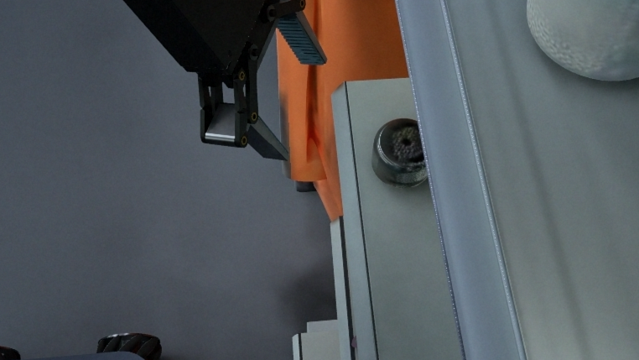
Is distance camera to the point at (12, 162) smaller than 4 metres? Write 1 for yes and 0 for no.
1

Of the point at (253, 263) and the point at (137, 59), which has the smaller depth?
The point at (253, 263).

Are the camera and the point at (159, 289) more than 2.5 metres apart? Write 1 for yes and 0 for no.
0

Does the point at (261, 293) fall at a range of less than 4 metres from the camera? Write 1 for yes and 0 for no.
1

